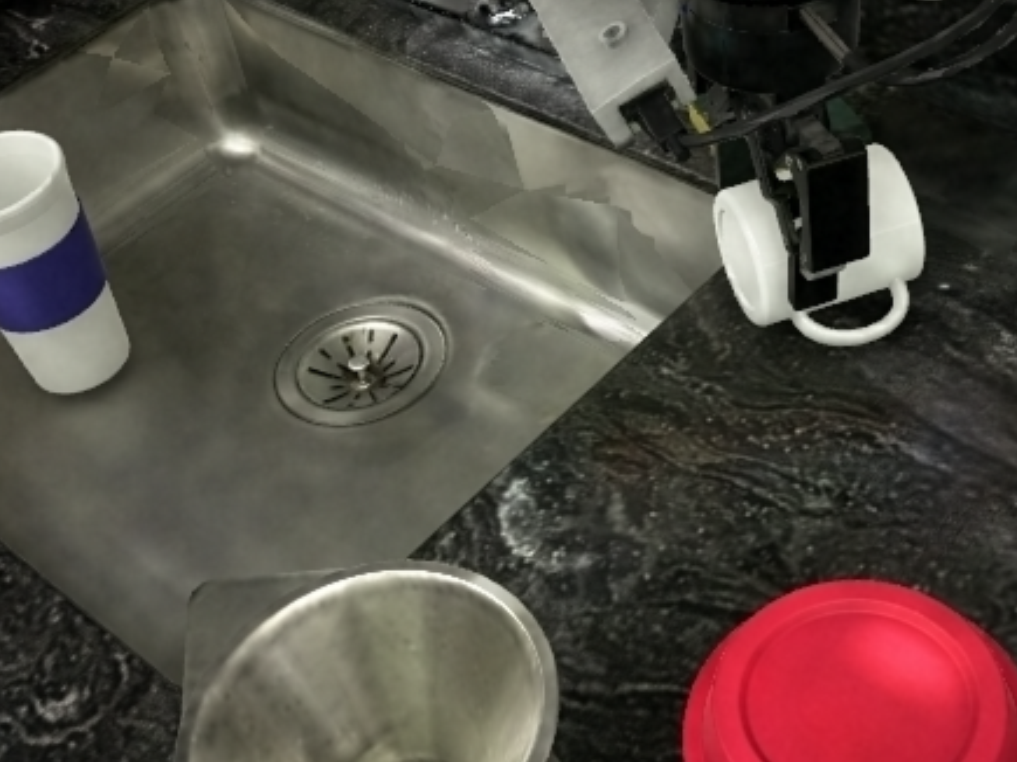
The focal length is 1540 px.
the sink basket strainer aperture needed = 8.2 cm
